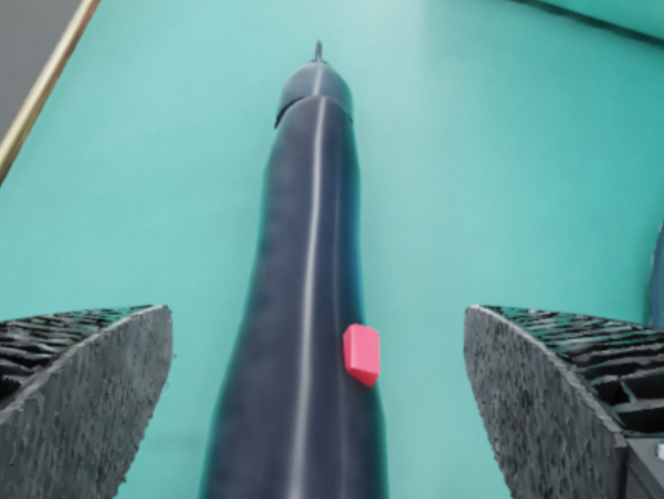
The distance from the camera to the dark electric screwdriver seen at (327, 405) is 164 mm.
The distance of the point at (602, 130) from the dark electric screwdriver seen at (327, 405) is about 181 mm.
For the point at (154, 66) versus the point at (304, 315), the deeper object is the point at (154, 66).
